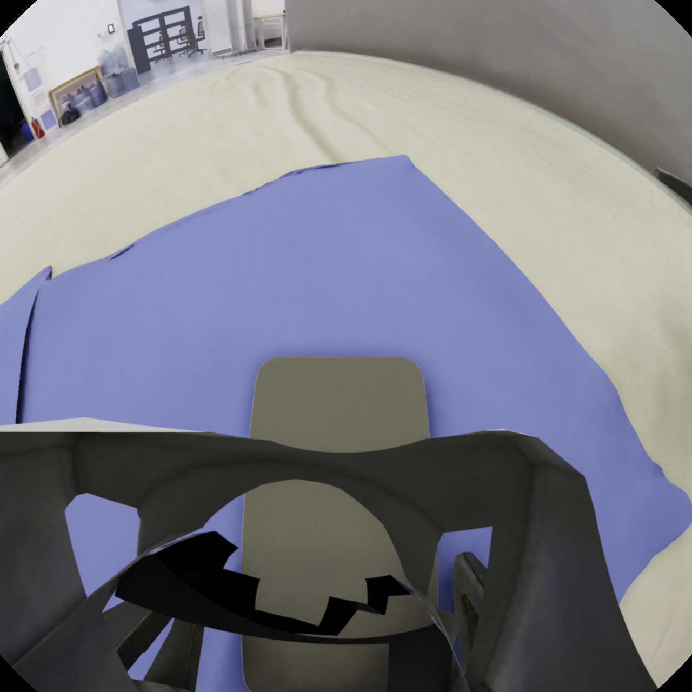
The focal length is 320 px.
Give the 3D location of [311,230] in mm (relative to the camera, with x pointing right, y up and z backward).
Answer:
(-25, 85, -222)

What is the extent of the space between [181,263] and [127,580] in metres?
0.236

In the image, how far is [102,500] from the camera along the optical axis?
12.2cm

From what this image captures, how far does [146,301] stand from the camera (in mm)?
190

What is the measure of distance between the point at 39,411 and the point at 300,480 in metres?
0.196

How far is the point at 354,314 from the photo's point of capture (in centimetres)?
18.4

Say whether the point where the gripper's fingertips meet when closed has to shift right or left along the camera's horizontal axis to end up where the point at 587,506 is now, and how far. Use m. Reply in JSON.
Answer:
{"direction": "right", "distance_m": 0.018}

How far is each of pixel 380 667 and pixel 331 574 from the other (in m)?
0.046

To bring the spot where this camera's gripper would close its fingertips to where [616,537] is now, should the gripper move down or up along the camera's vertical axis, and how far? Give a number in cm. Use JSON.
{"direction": "down", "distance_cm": 2.6}

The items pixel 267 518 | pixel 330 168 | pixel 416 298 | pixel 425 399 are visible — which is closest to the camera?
pixel 267 518

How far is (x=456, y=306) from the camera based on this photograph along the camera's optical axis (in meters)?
0.183

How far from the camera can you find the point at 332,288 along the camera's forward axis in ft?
0.633

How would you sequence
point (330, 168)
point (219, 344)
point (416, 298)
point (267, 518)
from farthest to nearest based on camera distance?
point (330, 168)
point (416, 298)
point (219, 344)
point (267, 518)

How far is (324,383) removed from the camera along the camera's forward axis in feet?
0.460

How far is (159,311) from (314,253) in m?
0.111

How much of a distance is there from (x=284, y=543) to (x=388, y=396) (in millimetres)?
75

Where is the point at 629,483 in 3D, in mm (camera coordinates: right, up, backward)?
(167, -81, -123)

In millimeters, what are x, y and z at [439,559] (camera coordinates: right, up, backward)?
(41, -94, -114)

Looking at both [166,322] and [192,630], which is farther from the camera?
[166,322]

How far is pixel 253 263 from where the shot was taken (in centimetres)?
20.2

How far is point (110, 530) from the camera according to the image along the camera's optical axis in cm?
11.4

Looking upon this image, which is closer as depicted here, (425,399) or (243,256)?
(425,399)

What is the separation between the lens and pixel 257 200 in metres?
0.244

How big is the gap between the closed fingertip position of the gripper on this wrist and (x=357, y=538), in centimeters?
1.7

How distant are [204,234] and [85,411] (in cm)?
15.7

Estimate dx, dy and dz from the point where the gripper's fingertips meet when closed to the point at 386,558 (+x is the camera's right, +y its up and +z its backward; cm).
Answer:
(2.1, 0.0, -0.7)
